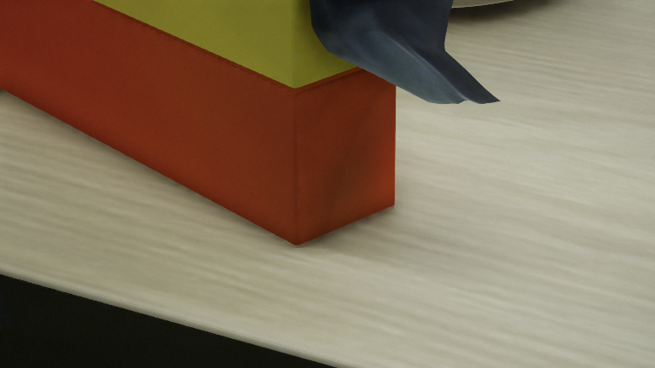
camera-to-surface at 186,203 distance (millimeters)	485
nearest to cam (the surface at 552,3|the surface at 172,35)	surface at 172,35
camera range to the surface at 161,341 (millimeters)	441
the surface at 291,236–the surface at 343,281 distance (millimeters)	21
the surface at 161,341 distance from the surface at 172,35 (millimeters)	77
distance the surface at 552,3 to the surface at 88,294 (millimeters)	206
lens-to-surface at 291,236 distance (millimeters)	465
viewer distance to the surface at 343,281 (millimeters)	451
